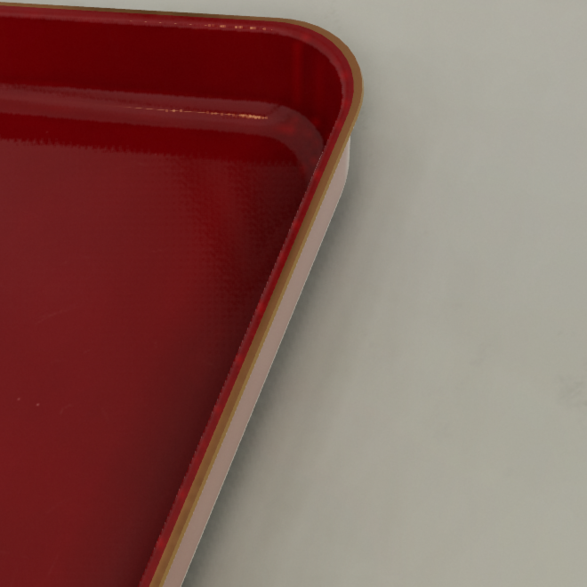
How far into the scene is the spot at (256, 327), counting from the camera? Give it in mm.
289mm.
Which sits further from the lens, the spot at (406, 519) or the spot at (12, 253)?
The spot at (12, 253).
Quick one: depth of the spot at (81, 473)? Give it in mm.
304mm.
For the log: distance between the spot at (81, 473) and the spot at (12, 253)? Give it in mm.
59mm.
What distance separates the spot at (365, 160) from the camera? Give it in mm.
343mm.
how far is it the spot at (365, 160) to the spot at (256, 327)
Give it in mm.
66mm.
